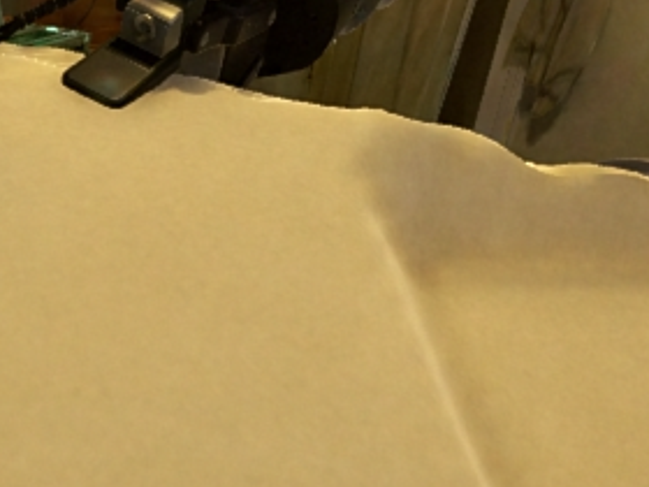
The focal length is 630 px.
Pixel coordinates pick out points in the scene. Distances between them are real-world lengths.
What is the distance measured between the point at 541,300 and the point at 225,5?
144 millimetres

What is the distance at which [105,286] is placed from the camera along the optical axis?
0.397ft

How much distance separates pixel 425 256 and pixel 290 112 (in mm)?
65

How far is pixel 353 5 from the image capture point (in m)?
0.289

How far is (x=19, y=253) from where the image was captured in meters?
0.118

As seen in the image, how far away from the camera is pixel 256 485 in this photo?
0.104 meters

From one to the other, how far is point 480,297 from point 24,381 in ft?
0.498

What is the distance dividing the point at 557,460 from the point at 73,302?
0.424 feet

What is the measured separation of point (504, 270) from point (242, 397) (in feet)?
0.432

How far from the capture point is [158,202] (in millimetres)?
145

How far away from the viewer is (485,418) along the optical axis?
18.3 centimetres

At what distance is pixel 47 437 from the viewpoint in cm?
9.5

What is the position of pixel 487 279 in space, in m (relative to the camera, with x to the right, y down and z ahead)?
(0.050, 0.010, 0.222)

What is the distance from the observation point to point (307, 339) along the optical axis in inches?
5.13

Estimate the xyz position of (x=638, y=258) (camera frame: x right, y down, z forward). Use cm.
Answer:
(9.8, 0.3, 23.0)

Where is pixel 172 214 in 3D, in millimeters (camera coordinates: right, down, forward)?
(-36, -7, 144)

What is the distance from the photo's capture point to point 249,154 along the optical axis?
0.174 metres
